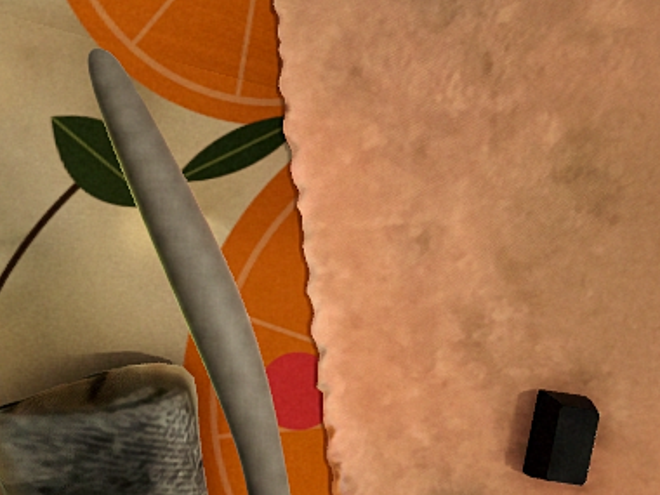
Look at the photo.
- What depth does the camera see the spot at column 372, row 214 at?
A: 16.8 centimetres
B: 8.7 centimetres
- A: 16.8 centimetres
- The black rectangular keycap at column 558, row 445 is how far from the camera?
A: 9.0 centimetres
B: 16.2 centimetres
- B: 16.2 centimetres
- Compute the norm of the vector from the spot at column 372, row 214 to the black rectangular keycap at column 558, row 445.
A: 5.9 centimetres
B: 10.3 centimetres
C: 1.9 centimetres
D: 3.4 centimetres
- B: 10.3 centimetres
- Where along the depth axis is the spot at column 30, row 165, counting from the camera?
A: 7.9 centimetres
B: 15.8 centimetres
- B: 15.8 centimetres
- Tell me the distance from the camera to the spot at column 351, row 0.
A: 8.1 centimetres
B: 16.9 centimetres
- B: 16.9 centimetres
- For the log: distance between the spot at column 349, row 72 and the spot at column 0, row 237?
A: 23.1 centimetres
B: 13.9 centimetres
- B: 13.9 centimetres
